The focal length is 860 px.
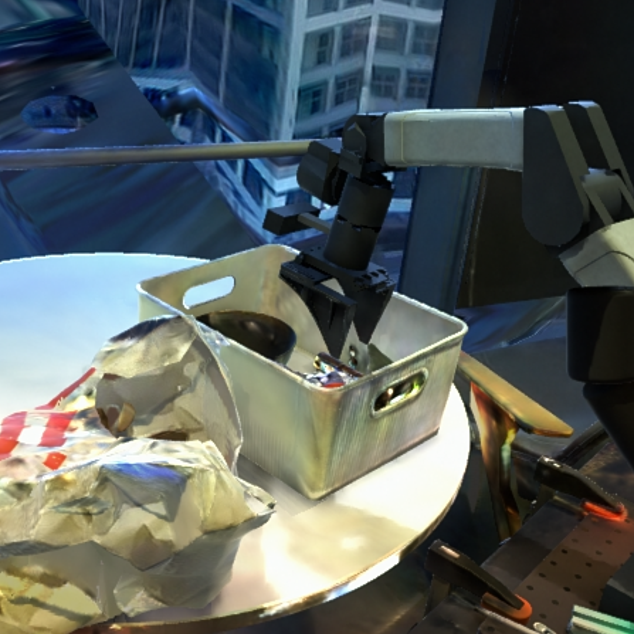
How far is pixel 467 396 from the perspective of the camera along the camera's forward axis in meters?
2.070

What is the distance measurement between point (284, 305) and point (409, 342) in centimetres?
25.0

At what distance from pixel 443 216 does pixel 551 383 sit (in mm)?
504

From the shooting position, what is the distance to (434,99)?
223.5cm

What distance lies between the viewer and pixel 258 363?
104.2 cm

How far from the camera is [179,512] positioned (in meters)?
0.718

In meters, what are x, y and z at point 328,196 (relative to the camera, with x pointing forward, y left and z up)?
(1.030, -0.013, 0.143)

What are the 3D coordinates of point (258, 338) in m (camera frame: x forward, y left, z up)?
(1.344, 0.091, -0.033)

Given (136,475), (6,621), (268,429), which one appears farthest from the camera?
(268,429)

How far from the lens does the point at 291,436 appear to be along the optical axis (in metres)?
1.042

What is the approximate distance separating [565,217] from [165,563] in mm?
465

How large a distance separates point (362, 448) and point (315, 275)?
0.229 m

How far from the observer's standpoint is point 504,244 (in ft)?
7.736

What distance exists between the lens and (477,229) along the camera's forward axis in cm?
227.5

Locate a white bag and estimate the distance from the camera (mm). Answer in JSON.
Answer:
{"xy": [135, 536], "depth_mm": 728}

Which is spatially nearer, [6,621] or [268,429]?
[6,621]

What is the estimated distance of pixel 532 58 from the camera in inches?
84.25

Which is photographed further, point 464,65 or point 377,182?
point 464,65
